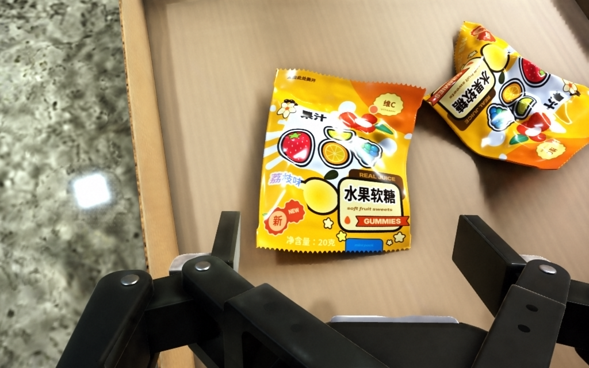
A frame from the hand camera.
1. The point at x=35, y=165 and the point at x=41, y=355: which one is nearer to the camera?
The point at x=41, y=355.
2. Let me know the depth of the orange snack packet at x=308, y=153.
219 millimetres.
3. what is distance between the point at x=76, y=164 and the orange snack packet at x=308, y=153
140 millimetres.
